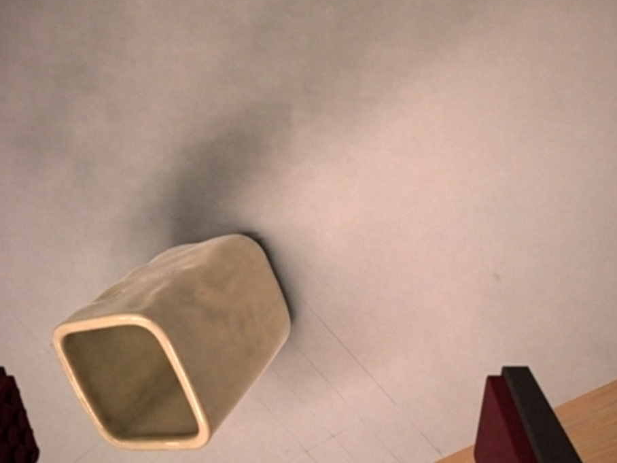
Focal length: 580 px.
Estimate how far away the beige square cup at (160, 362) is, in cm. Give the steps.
Real span ≈ 12.6 cm
Endpoints: (85, 411), (279, 287)
Apparent span = √((279 − 85)² + (411 − 287)²) = 230 px
Distance from the camera = focal length × real span ÷ apparent span = 580 × 12.6 ÷ 230 = 31.8 cm
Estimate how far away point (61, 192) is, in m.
0.41
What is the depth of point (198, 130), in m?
0.35
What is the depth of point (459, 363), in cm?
34.1
